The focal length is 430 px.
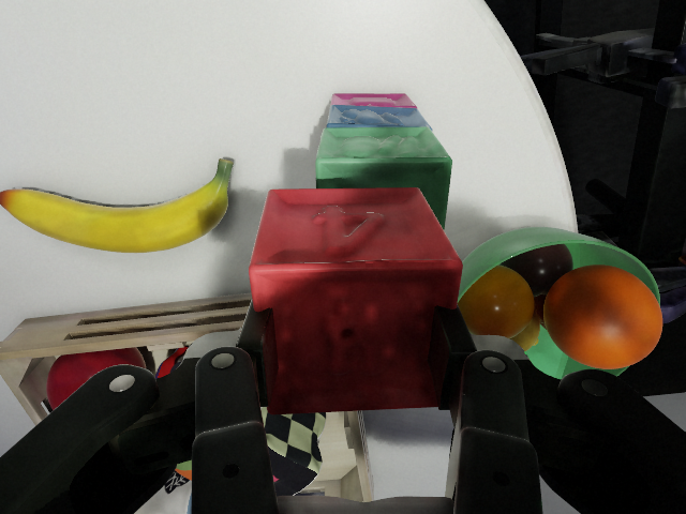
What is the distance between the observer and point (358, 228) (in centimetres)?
12.7

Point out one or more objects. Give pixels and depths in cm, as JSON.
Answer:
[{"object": "red cube", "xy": [366, 300], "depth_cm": 11.5}, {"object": "banana", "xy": [41, 208], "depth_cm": 32.2}, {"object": "blue cube", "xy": [394, 118], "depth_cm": 24.0}, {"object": "orange fruit", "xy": [586, 303], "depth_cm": 28.0}]

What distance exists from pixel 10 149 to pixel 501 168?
37.7 cm

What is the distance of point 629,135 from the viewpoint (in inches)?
54.26

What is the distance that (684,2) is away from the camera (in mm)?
348

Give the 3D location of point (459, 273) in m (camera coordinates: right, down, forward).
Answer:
(0.029, 0.004, 0.109)

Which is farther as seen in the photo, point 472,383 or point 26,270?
point 26,270

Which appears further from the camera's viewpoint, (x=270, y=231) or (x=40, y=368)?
(x=40, y=368)

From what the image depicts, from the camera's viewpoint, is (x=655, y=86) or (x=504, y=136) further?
(x=655, y=86)

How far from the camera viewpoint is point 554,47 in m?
1.098

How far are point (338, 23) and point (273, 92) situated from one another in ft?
0.210

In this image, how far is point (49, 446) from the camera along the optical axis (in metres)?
0.073

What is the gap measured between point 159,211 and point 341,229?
0.239 metres

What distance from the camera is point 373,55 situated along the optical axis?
29.9cm

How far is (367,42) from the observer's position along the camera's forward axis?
0.967ft

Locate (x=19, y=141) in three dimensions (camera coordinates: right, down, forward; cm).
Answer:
(-24.5, -8.7, 32.7)

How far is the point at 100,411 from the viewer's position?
80 mm

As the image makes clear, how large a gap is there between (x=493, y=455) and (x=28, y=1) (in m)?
0.372
